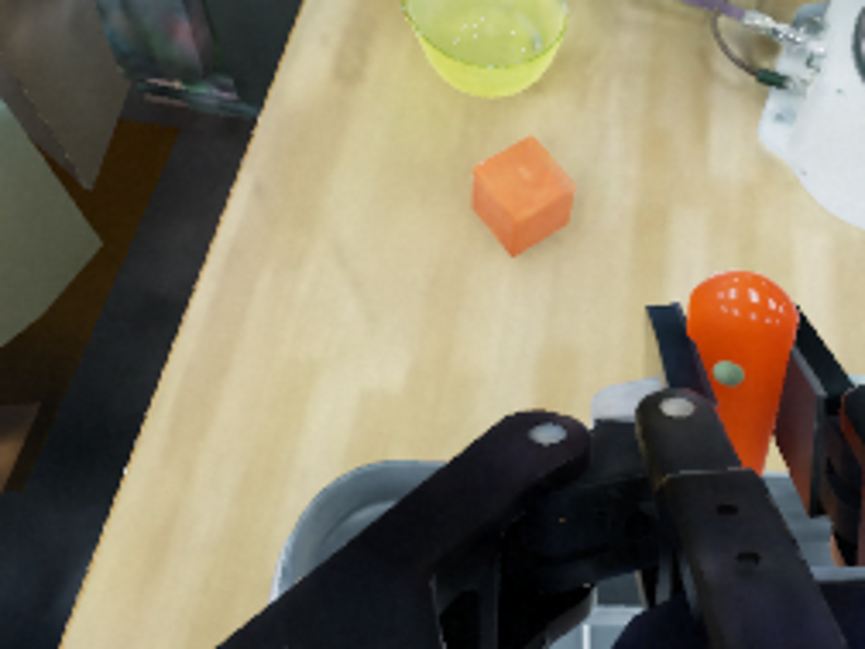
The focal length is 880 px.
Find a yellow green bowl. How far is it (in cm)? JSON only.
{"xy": [468, 12], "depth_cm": 70.8}
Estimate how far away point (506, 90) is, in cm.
65.5
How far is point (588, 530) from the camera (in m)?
0.12
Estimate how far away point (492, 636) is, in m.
0.10
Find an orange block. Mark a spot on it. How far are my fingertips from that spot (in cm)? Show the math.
Where the fingertips would meet: at (717, 351), depth ~ 17.0 cm
Orange block: at (513, 180), depth ~ 58.2 cm
Ahead = object depth - fingertip depth = 58.2 - 17.0 = 41.2 cm
Right of the fingertips ~ -5.8 cm
Down from the fingertips ~ -4.2 cm
Total distance = sqrt(ahead**2 + right**2 + down**2) = sqrt(41.2**2 + (-5.8)**2 + (-4.2)**2) = 41.8 cm
